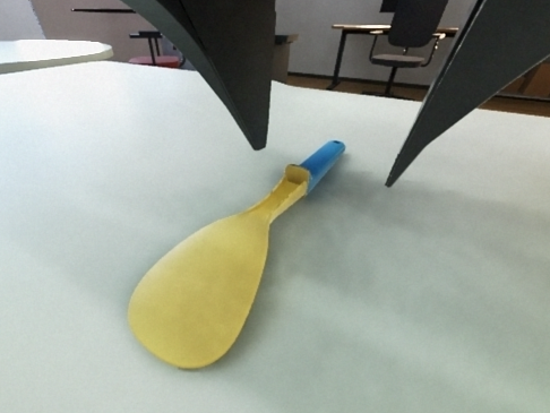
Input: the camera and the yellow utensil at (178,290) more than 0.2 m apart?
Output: no
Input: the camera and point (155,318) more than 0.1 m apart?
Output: no
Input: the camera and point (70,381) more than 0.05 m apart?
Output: yes
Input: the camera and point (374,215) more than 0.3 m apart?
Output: no
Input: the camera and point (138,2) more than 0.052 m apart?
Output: yes
